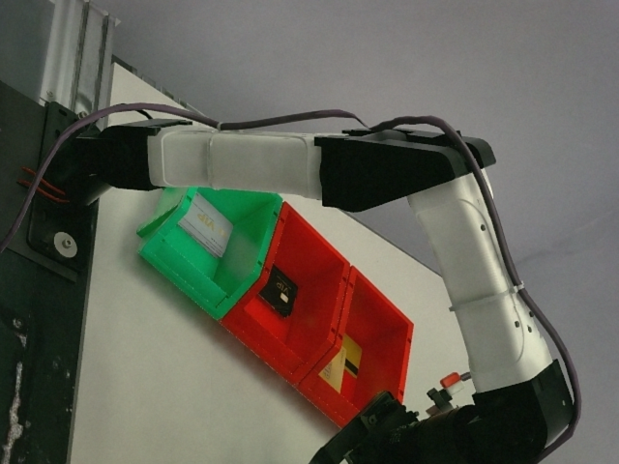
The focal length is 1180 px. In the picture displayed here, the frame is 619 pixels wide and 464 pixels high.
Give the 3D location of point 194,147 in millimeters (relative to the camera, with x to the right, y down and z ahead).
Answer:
(-108, -80, 1109)

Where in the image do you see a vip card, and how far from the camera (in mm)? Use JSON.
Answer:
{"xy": [215, 229], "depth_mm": 1387}

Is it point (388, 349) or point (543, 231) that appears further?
point (543, 231)

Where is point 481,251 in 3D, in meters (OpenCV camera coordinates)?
(0.143, 0.016, 0.980)

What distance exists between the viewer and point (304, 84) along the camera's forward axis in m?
1.541

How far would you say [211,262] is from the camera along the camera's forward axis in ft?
4.468

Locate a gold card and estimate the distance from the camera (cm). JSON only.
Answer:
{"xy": [356, 349], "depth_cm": 149.9}

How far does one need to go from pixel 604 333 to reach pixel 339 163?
80.4 centimetres

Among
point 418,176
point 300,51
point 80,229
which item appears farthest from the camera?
point 300,51

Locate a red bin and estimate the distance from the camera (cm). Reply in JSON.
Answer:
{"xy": [393, 329], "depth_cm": 148.3}

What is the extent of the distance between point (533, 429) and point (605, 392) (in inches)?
27.66

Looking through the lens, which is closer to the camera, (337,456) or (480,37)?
(337,456)

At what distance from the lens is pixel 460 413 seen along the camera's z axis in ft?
3.392

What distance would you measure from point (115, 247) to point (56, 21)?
0.949 ft

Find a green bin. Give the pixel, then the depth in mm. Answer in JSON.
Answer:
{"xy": [219, 273], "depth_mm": 1349}

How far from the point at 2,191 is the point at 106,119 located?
0.221 metres

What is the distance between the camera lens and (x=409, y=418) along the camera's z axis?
1143 mm

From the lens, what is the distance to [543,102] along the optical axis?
1582 mm

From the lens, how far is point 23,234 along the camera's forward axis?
1.157 m

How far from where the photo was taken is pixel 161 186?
3.730 ft

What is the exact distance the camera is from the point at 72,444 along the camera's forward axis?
1088 mm
